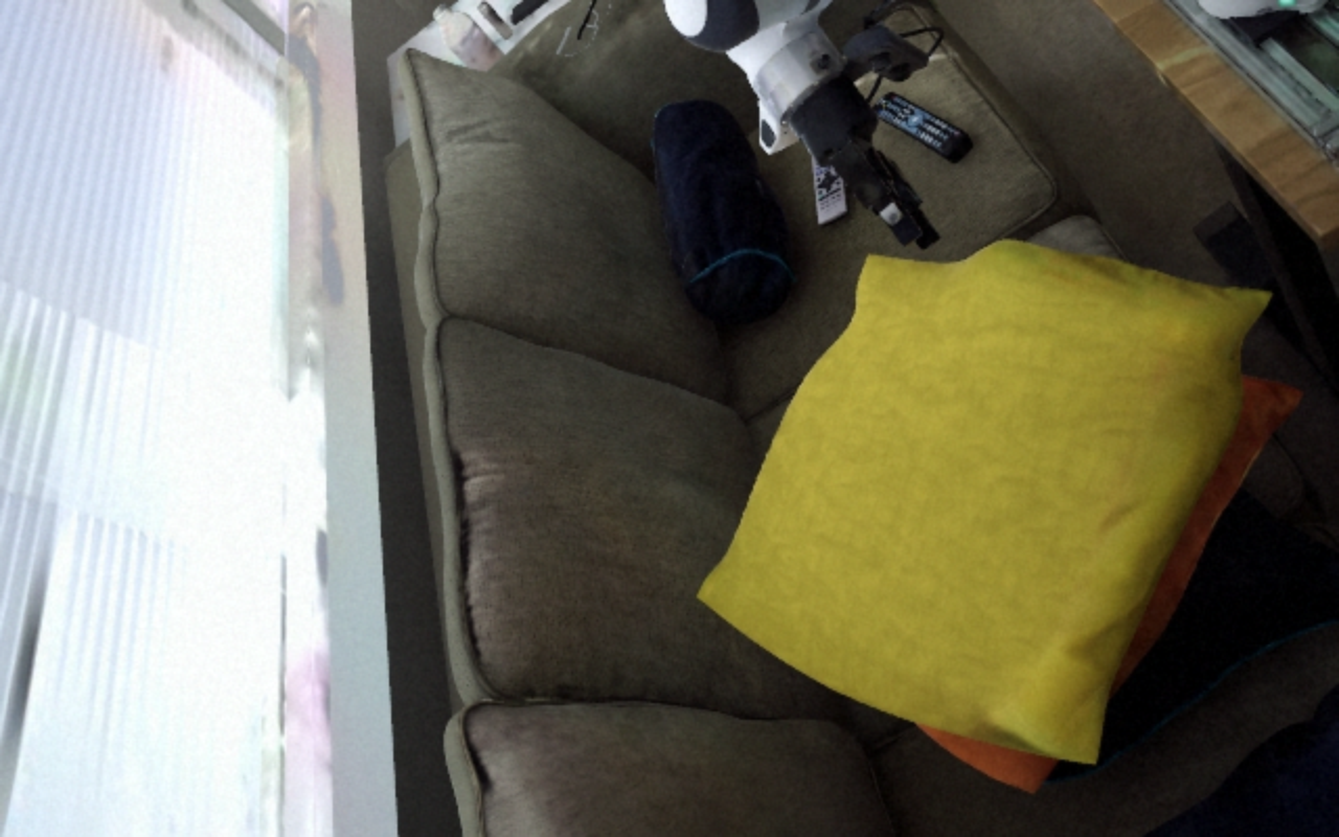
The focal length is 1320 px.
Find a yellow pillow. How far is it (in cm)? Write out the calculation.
Location: (886, 524)
Edge pixels: (882, 711), (1075, 253)
Size in pixels = sqrt((1075 - 882)^2 + (711 - 253)^2) = 497 px
Physical size ≈ 44.3 cm
Depth = focal length * physical size / size in pixels = 1320 * 44.3 / 497 = 117.7 cm
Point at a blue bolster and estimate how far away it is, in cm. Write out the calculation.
Location: (737, 220)
Edge pixels: (663, 224), (778, 197)
Size in pixels = sqrt((778 - 663)^2 + (224 - 197)^2) = 118 px
Physical size ≈ 18.3 cm
Depth = focal length * physical size / size in pixels = 1320 * 18.3 / 118 = 204.7 cm
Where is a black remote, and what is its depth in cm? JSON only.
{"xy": [952, 149], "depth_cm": 189.9}
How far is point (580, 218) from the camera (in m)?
1.928
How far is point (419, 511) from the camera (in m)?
2.124
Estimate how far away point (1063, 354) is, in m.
1.135
